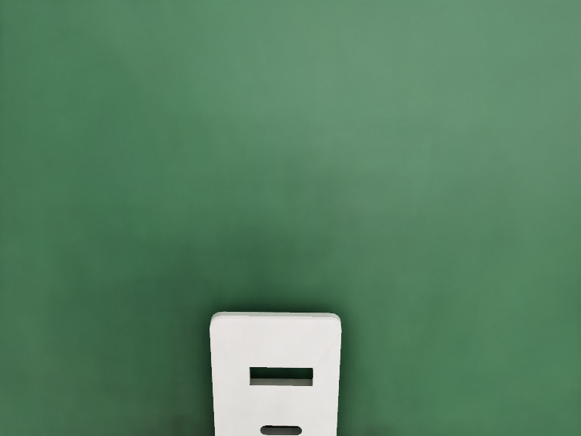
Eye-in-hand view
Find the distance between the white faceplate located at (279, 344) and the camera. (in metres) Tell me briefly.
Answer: It's about 0.104 meters away.
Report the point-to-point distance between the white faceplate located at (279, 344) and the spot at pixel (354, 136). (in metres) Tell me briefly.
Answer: My estimate is 0.038 meters.
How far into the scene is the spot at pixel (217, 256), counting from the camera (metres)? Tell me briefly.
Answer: 0.103 meters.
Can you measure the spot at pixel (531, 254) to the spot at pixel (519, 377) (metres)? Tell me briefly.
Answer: ~0.026 meters
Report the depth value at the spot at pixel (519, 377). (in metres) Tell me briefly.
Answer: Roughly 0.112 meters.
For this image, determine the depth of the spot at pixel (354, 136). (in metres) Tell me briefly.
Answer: Close to 0.095 meters.
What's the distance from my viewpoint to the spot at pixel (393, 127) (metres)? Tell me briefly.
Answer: 0.094 meters from the camera.
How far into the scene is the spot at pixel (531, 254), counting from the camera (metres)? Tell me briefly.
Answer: The camera is 0.103 meters from the spot at pixel (531, 254).
